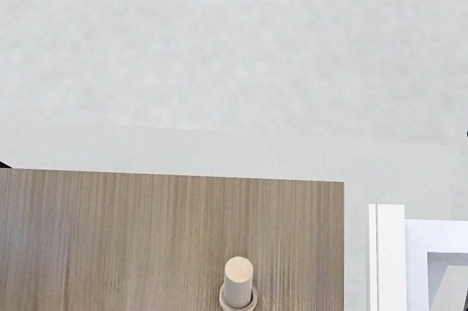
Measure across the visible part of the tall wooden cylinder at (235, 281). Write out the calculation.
True size ≈ 2.9 cm
Opposite edges: (224, 281), (251, 283)
Apparent size = √((251 - 224)² + (283 - 281)²) = 27 px
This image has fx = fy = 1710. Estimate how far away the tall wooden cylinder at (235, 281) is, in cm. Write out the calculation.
Depth = focal length × true size / apparent size = 1710 × 2.9 / 27 = 183.7 cm
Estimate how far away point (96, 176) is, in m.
1.926
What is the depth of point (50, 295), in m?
1.867
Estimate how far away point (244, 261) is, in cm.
178.8
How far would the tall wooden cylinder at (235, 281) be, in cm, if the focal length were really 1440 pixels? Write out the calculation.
Depth = focal length × true size / apparent size = 1440 × 2.9 / 27 = 154.7 cm
